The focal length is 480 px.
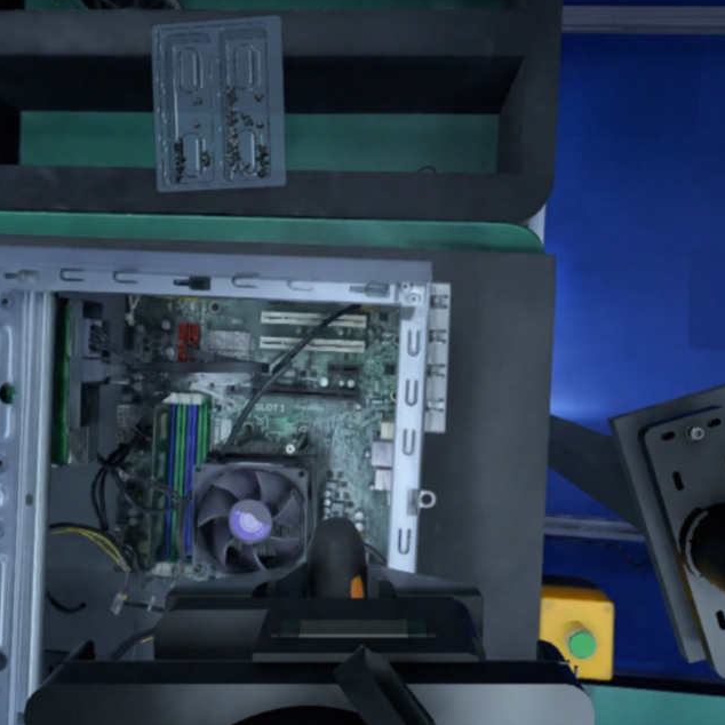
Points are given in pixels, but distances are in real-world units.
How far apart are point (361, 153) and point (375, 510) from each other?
37.0cm

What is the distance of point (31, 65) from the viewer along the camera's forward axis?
453mm

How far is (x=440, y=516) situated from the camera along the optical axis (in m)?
0.410

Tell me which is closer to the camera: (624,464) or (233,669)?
(233,669)

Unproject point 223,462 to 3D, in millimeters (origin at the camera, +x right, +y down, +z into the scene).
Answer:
(-98, 71, 339)

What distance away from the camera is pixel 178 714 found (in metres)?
0.086

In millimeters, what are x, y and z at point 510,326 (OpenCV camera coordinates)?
(125, -30, 404)

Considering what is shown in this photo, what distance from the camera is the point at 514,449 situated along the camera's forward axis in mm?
405

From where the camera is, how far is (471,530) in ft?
1.339

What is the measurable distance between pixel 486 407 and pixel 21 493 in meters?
0.331

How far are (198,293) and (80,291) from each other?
0.066 m

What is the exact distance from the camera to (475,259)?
41.0cm

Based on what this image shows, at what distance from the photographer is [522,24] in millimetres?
407

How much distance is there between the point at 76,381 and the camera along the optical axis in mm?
285

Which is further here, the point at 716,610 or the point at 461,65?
the point at 461,65

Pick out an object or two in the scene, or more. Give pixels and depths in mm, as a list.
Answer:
- green pallet board (301, 228): 424 mm
- plastic screw tray (198, 46): 423 mm

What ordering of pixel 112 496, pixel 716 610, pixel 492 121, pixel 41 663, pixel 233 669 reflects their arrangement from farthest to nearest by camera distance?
pixel 492 121
pixel 112 496
pixel 716 610
pixel 41 663
pixel 233 669

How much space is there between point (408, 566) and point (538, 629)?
0.758 ft
